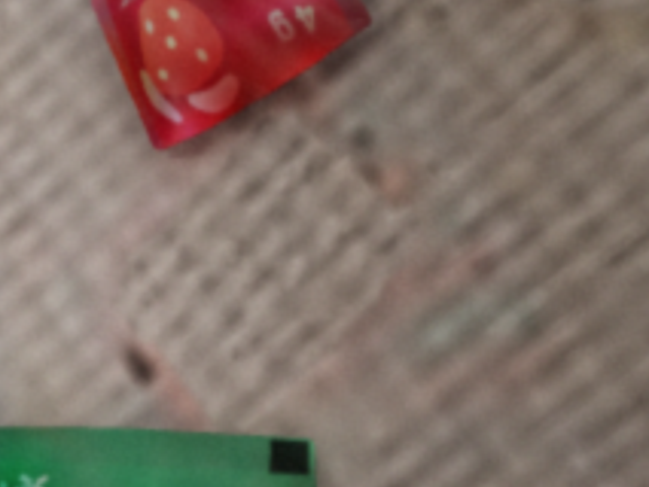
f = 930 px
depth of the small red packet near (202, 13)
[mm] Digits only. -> 207
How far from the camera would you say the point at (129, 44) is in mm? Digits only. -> 215
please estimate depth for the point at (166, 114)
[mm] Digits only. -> 212
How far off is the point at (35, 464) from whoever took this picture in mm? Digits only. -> 217
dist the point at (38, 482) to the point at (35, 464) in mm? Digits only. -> 4
